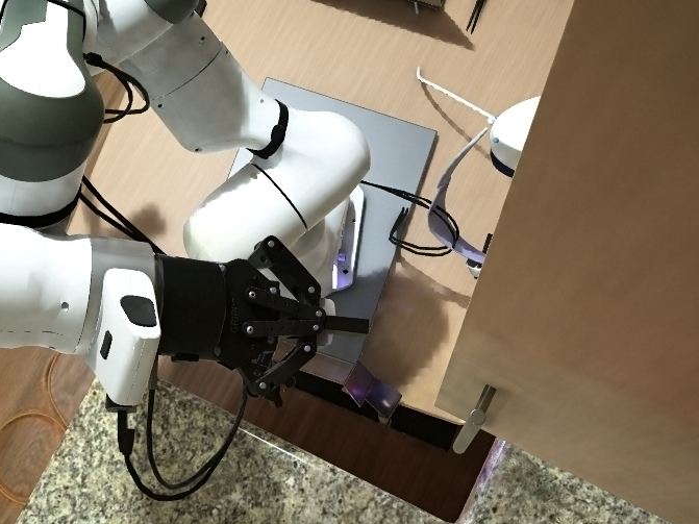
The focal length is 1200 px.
the spot at [430, 374] camera range	1.76 meters
the spot at [149, 48] observed depth	1.29 meters
the spot at [596, 243] camera depth	0.50 meters
the spot at [136, 387] / the spot at [79, 396] distance	1.83 meters
measured depth of the spot at [230, 220]	1.39 meters
range to the spot at [265, 114]	1.37 meters
depth at the spot at [136, 387]	0.83 meters
the spot at [230, 220] → the spot at [596, 243] length	0.93 meters
